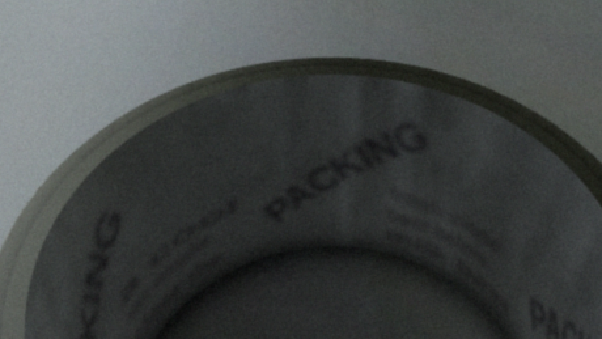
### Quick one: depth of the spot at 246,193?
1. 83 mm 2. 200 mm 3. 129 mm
3. 129 mm

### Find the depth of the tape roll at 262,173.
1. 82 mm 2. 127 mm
2. 127 mm

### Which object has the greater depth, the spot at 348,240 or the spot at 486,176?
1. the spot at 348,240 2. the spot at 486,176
1. the spot at 348,240

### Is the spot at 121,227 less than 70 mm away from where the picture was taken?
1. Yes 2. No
2. No

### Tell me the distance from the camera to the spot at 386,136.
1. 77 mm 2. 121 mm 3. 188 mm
2. 121 mm

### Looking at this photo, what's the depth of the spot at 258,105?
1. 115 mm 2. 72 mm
1. 115 mm

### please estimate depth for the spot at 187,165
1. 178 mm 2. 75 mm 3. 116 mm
3. 116 mm

